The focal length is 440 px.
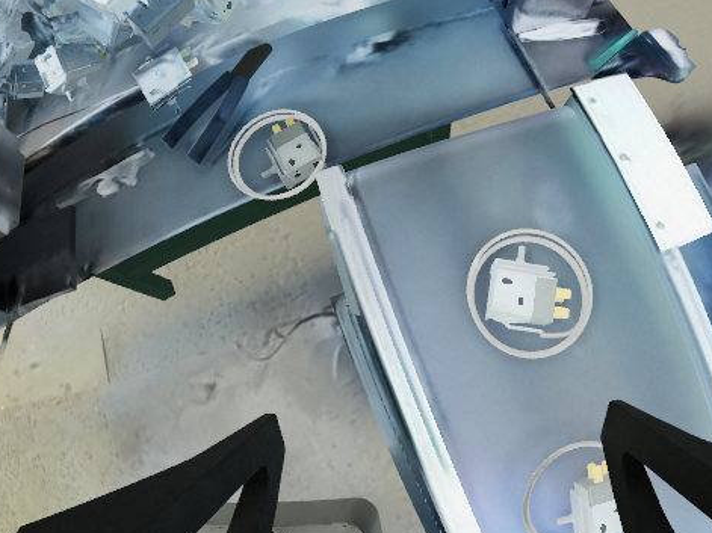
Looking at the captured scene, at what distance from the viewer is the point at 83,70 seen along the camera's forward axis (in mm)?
310

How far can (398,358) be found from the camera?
0.283 m

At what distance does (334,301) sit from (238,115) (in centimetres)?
26.1

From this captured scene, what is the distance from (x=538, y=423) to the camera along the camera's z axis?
0.849ft

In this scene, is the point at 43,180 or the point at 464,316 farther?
the point at 43,180

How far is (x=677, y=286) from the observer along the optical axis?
25.8 cm

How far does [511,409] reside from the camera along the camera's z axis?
264 mm

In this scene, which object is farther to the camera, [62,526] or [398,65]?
[398,65]

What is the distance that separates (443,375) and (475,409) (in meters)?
0.031

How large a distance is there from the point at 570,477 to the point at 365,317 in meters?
0.179

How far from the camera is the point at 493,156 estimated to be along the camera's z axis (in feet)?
1.008

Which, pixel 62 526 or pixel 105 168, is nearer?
pixel 62 526

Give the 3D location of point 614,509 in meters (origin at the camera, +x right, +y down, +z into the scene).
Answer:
(0.158, 0.161, 0.215)

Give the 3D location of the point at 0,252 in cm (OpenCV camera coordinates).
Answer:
(-40.9, -1.1, 38.7)

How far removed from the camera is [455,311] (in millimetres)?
285

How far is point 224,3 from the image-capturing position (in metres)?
0.286

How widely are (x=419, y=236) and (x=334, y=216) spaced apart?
6.1 cm
